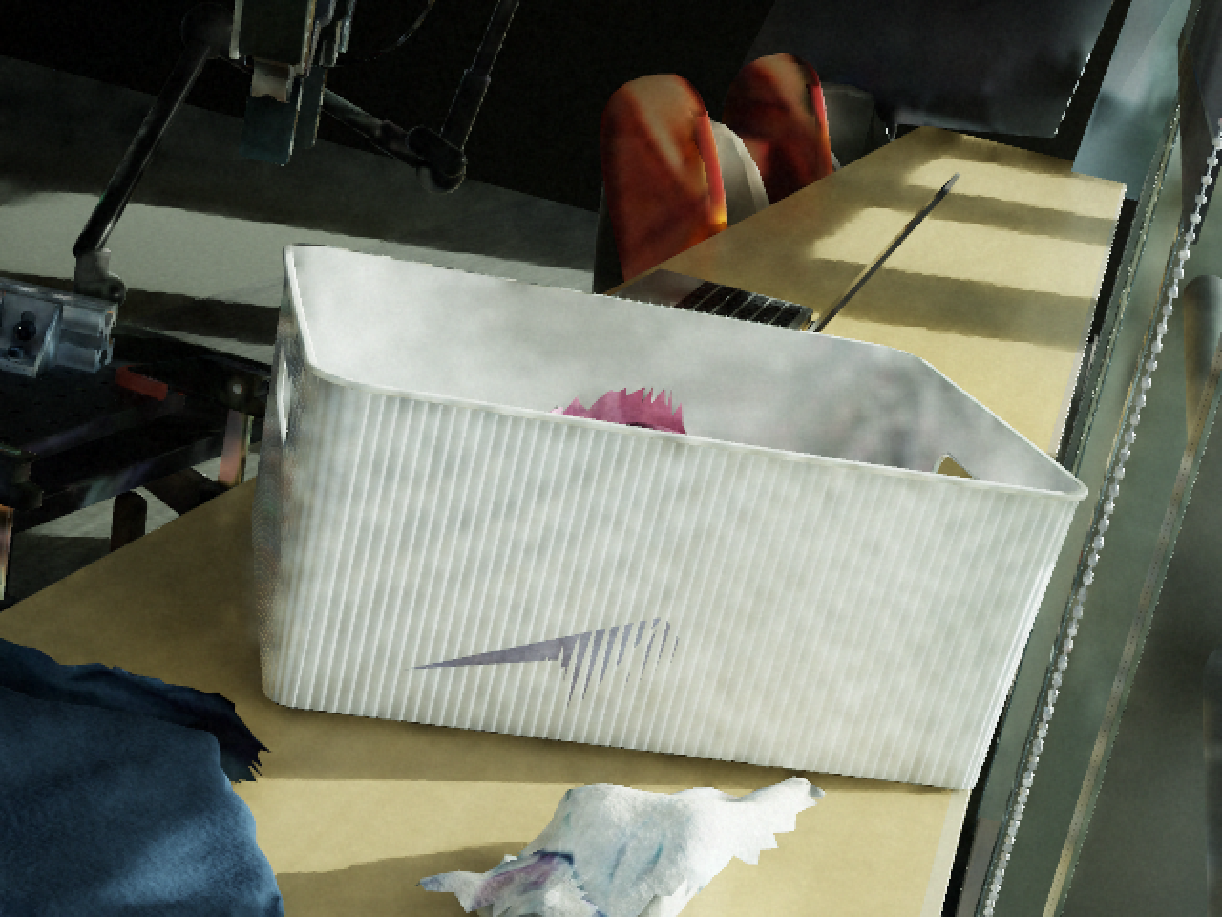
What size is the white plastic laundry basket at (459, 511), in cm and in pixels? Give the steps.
Actual size ≈ 38.5 cm
Edges: (258, 470), (1053, 568)
Size in pixels = √((1053 − 258)² + (568 − 470)²) = 801 px
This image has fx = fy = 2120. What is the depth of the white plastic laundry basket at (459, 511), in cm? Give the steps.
Depth = focal length × actual size / size in pixels = 2120 × 38.5 / 801 = 101.9 cm
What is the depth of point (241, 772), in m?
0.88
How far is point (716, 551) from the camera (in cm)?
98.1
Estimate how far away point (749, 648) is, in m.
1.00
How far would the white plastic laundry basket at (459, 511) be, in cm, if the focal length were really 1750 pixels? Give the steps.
Depth = focal length × actual size / size in pixels = 1750 × 38.5 / 801 = 84.1 cm
